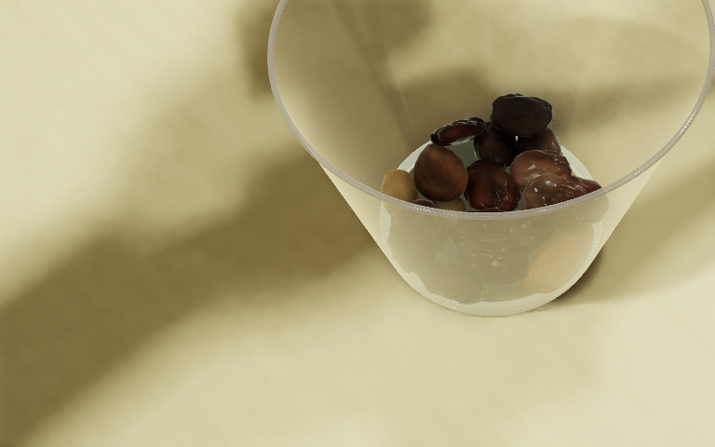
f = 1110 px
Query: Give me the range from the camera to the almond at (436, 164). (Unit: cm)
Result: about 27.3cm
Query: Estimate how far from the lens the raisin at (515, 105) is. (Unit: cm)
Result: about 27.5cm
Query: What depth would a depth sensor at the camera report for the cranberry at (487, 180)? (Unit: cm)
Result: about 27.2cm
Query: Checking: how far is the spot at pixel (317, 309) from my camera right now? (Unit: cm)
Result: about 26.9cm
Query: Depth estimate for the spot at pixel (186, 443), please. (Unit: cm)
Result: about 25.3cm
Query: Guess how far the spot at pixel (699, 153) is from the lens. (Unit: cm)
Result: about 28.2cm
